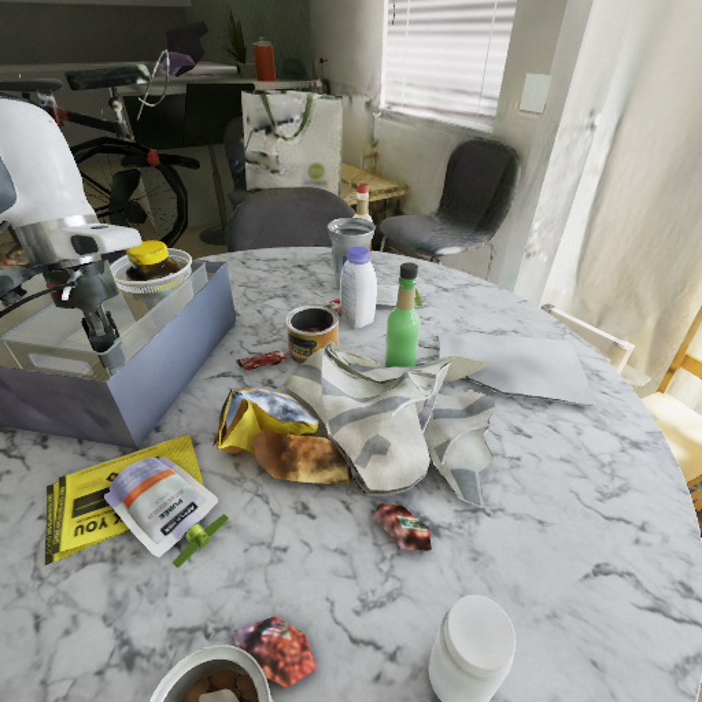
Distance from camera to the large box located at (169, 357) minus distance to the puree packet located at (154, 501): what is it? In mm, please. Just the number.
118
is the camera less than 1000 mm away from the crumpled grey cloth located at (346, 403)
yes
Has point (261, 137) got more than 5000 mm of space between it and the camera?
no
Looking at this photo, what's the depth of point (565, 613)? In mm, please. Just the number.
381
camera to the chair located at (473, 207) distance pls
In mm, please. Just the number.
1886
